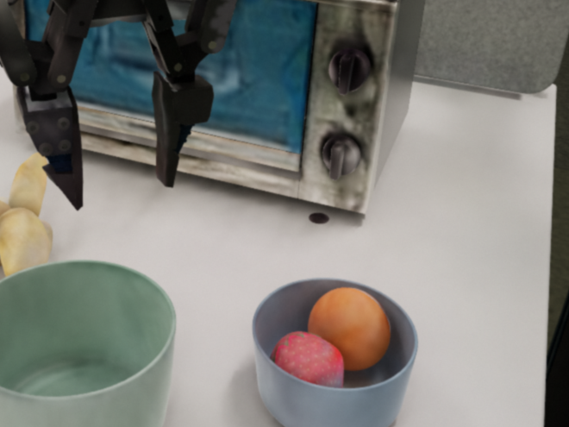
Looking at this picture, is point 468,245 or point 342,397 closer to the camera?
point 342,397

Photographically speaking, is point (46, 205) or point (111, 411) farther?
point (46, 205)

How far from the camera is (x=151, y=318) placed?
51.5cm

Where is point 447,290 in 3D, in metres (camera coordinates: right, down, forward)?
(0.136, 0.064, 0.658)

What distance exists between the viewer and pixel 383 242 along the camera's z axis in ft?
2.335

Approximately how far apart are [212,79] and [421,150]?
278mm

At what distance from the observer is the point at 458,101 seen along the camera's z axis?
1000mm

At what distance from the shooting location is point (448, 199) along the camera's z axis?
787 mm

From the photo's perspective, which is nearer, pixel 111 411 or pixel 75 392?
pixel 111 411

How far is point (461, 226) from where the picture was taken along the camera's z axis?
2.446ft

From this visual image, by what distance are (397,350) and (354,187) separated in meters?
0.204

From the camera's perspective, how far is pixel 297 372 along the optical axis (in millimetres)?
499

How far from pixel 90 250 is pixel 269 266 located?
154 millimetres

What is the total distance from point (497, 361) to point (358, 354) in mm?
121

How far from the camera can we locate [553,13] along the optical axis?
3.198ft

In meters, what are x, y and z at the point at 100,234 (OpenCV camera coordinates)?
(-0.163, 0.018, 0.689)

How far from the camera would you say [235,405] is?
0.530 meters
